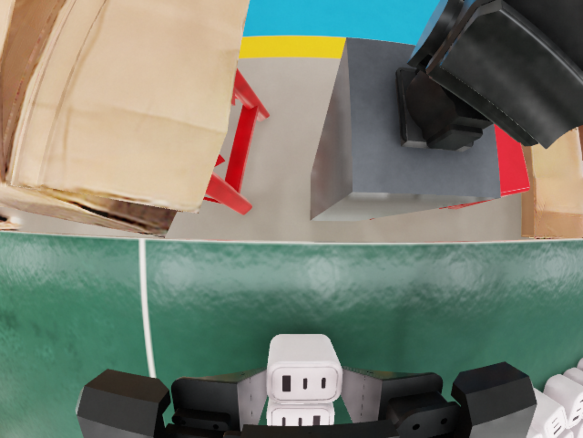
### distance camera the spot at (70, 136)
160 mm

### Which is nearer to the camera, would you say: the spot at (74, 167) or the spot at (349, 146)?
the spot at (74, 167)

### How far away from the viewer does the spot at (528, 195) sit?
870 mm

